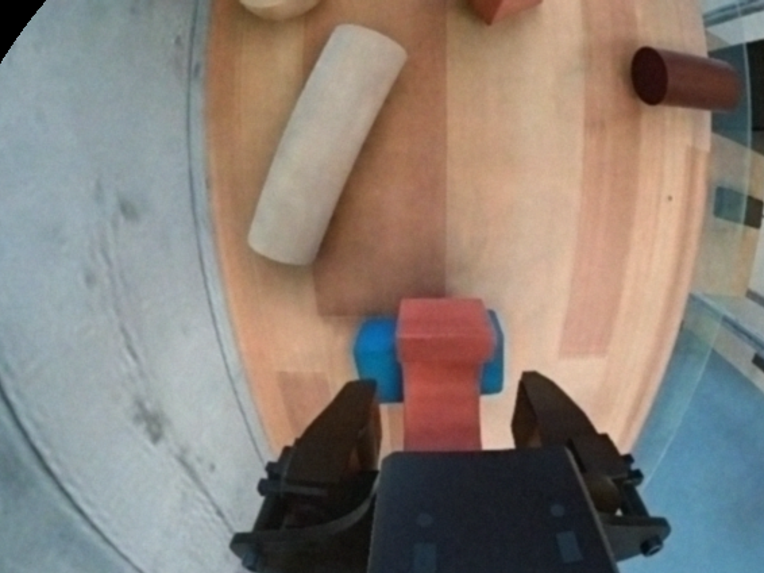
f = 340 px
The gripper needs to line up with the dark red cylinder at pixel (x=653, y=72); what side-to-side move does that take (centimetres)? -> 8.6 cm right or so.
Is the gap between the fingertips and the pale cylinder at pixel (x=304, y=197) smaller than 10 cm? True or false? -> true
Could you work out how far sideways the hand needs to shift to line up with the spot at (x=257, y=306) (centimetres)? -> Estimate: 9.0 cm left.
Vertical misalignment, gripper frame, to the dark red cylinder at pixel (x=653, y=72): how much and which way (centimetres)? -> Go 12.6 cm up.
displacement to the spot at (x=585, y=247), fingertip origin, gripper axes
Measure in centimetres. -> Head 6.6 cm right, 4.3 cm up and 4.9 cm forward.
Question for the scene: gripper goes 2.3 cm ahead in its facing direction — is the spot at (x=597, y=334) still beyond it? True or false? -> true
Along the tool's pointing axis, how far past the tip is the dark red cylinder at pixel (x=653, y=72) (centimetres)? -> Roughly 3.0 cm.
